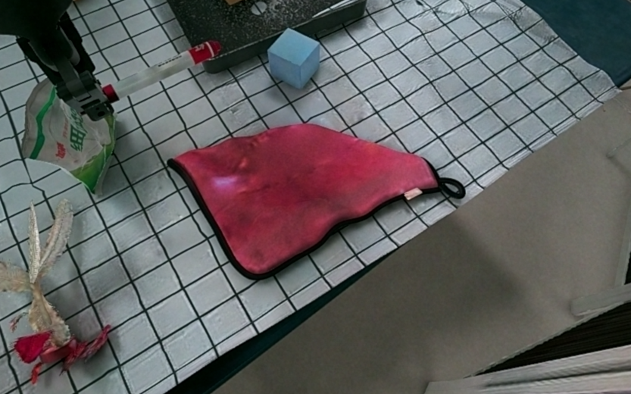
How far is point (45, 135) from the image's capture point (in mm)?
450

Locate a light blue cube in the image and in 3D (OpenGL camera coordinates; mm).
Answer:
(296, 58), at (-26, 186, -594)

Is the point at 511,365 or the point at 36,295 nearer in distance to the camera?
the point at 36,295

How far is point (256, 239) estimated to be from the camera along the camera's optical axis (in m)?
0.534

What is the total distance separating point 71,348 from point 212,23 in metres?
0.480

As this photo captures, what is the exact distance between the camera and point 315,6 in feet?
2.275

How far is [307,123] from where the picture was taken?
60.9 cm

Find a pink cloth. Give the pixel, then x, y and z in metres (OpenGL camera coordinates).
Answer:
[304, 167], at (-0.014, 0.038, -0.572)

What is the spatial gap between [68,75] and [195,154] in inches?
10.22

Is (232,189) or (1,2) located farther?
(232,189)

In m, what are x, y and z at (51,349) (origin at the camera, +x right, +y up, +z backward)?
(-0.274, -0.158, -0.466)

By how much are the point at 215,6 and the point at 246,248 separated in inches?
15.64

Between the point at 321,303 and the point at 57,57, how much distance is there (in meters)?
0.363

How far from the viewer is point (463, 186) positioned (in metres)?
0.558

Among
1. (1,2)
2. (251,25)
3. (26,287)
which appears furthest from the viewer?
(251,25)

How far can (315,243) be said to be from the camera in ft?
1.776

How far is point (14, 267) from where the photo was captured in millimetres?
463

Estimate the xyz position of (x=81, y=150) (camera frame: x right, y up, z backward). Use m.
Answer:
(-0.262, 0.052, -0.495)

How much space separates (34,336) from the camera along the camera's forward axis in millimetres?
434
